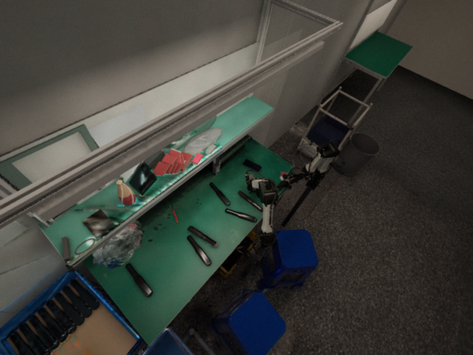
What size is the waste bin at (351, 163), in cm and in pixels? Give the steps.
True span ~ 59.4 cm
Opposite edges: (338, 170), (371, 137)
Apparent span = sqrt((371 - 338)**2 + (170 - 137)**2) = 47 px
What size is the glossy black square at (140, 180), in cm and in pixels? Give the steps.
True span ~ 11.8 cm
Opposite edges: (134, 188), (150, 171)
Apparent span = sqrt((150 - 134)**2 + (188 - 171)**2) = 23 px
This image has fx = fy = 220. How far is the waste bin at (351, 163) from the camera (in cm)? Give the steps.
Depth = focal length * true span / apparent span = 220 * 59.4 / 47 = 278.0 cm
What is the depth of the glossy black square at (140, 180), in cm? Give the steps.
Depth = focal length * true span / apparent span = 220 * 11.8 / 23 = 112.9 cm
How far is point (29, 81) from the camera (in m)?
0.67
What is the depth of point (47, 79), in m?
0.70
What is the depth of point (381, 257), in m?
2.50
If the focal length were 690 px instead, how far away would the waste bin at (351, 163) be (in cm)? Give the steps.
Depth = focal length * true span / apparent span = 690 * 59.4 / 47 = 872.0 cm
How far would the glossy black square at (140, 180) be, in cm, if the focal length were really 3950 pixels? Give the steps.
Depth = focal length * true span / apparent span = 3950 * 11.8 / 23 = 2026.5 cm
